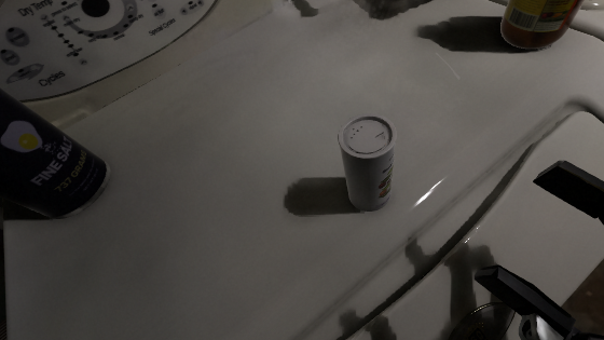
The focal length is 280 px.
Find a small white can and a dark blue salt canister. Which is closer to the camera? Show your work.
Small white can: at (359, 177), depth: about 21.2 cm
Dark blue salt canister: at (70, 174), depth: about 29.7 cm
Compare the depths: 21.2 < 29.7
Closer to the camera: small white can
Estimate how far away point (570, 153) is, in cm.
28.8
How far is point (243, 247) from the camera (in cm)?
26.5
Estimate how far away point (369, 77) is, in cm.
35.9
